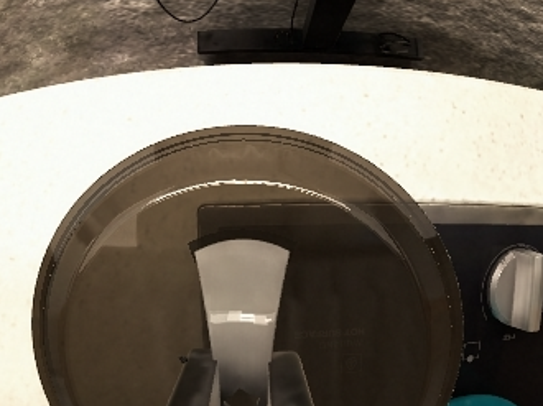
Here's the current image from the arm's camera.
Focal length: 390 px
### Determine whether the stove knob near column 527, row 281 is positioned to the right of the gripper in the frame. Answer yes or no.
yes

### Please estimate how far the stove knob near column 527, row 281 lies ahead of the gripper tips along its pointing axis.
0.080 meters

